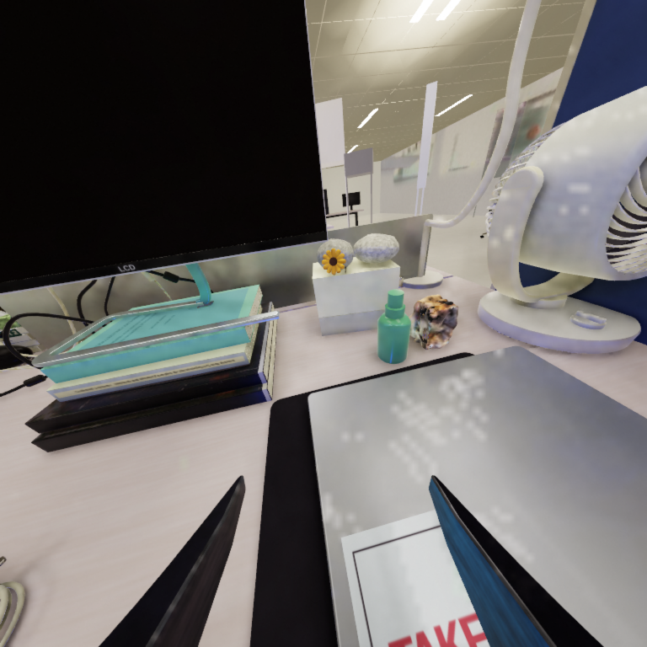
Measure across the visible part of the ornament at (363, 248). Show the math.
Physical size ≈ 13.7 cm
Endpoints: (317, 260), (396, 240)
Size in the image = √((396 − 317)² + (260 − 240)²) = 81 px
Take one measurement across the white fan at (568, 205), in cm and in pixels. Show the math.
Physical size ≈ 28.7 cm
Endpoints: (557, 350), (576, 116)
Size in the image = √((576 − 557)² + (350 − 116)²) = 235 px
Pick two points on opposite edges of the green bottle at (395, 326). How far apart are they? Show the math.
Physical size ≈ 4.5 cm
Endpoints: (377, 326), (410, 326)
Size in the image = 410 − 377 = 33 px
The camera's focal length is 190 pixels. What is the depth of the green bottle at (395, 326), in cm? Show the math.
Depth = focal length × physical size / size in the image = 190 × 4.5 / 33 = 25.9 cm
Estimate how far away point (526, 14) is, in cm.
23.8
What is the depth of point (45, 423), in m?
0.242
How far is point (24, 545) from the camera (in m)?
0.177
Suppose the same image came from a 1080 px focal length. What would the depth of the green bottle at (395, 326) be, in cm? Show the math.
Depth = focal length × physical size / size in the image = 1080 × 4.5 / 33 = 147.3 cm
